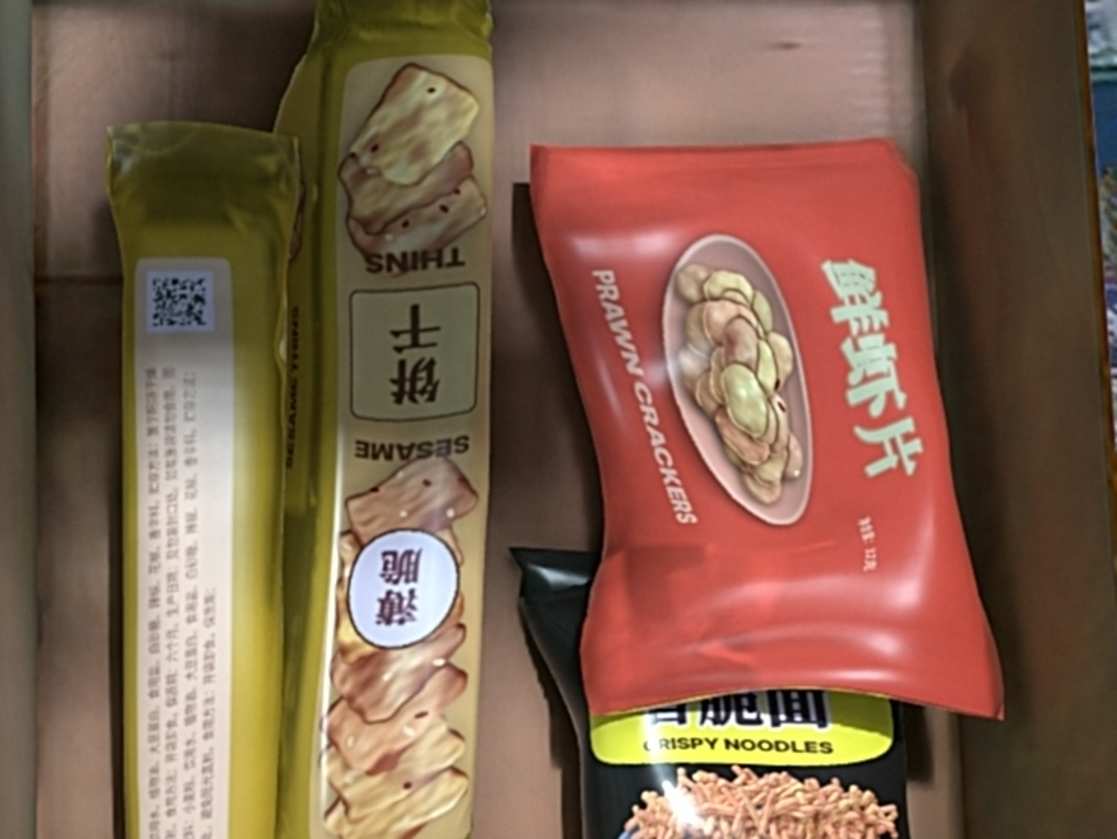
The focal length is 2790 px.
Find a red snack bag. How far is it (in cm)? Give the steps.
Pixel: (784, 259)
Opposite edges: (596, 450), (944, 412)
Size in pixels = √((944 - 596)² + (450 - 412)²) = 350 px
Physical size ≈ 8.1 cm
Depth = focal length × physical size / size in pixels = 2790 × 8.1 / 350 = 64.6 cm
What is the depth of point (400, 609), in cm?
63.9
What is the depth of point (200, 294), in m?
0.639
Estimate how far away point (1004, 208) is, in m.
0.640
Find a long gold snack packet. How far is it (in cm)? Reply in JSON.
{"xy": [214, 274], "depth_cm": 64.0}
